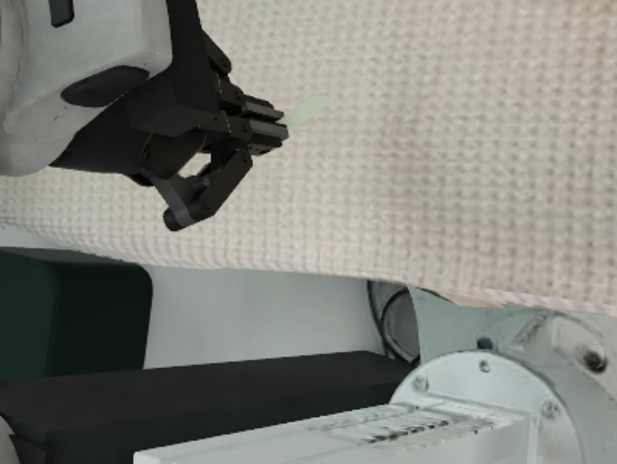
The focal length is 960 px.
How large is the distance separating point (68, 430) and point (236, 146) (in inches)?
15.11

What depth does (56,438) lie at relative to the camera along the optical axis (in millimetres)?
781

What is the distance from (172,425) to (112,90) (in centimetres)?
57.6

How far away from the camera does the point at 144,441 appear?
2.838 ft

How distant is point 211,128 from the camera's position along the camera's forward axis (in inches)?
18.75

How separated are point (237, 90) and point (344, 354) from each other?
2.889 ft

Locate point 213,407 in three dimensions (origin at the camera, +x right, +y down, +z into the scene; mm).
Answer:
(-92, 169, 937)

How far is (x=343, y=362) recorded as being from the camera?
1291mm

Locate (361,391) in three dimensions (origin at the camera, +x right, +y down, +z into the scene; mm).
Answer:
(64, 191, 1155)

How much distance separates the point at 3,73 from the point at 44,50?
0.66 inches

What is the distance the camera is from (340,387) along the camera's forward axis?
1.13 metres

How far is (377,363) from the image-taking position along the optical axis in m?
1.32

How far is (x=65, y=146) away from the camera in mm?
391

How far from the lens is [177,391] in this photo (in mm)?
975
